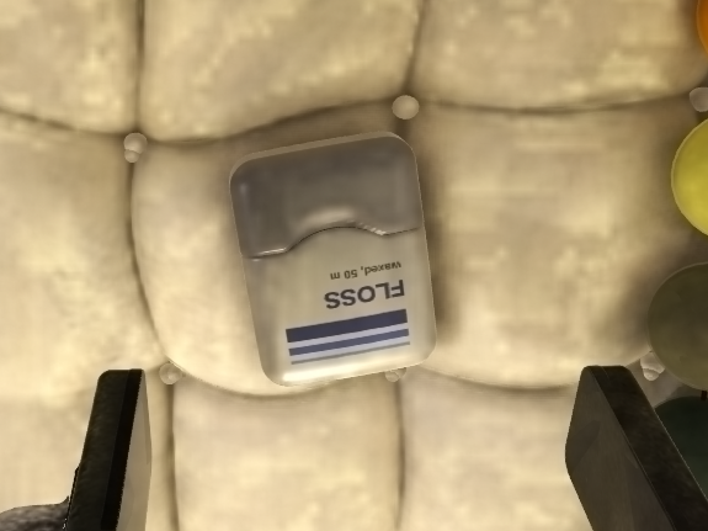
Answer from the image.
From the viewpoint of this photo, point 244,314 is 20.6cm away.
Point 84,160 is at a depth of 20.0cm.
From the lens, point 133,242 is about 20.9cm away.
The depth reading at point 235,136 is 20.2cm.
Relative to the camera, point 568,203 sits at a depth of 19.9cm.
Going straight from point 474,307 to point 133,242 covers 8.2cm.
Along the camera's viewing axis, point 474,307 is 21.0cm out.
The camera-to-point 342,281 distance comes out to 19.4cm.
